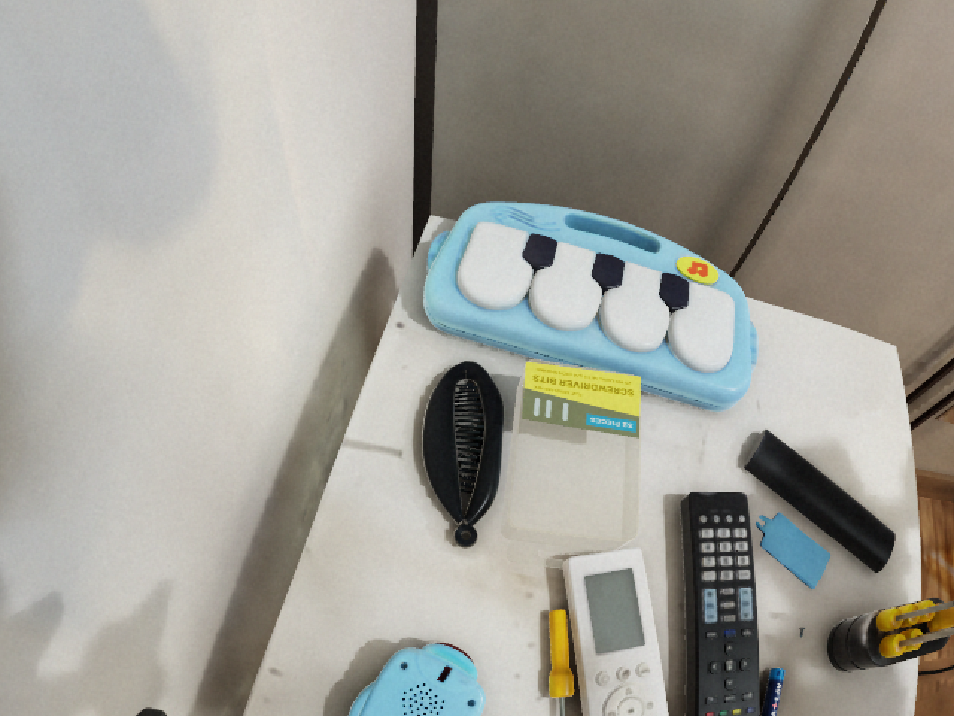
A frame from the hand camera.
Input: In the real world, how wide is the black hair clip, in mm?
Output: 53 mm
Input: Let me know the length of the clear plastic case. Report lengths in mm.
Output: 125 mm
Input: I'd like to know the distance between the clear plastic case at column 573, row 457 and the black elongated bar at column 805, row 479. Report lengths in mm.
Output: 197 mm
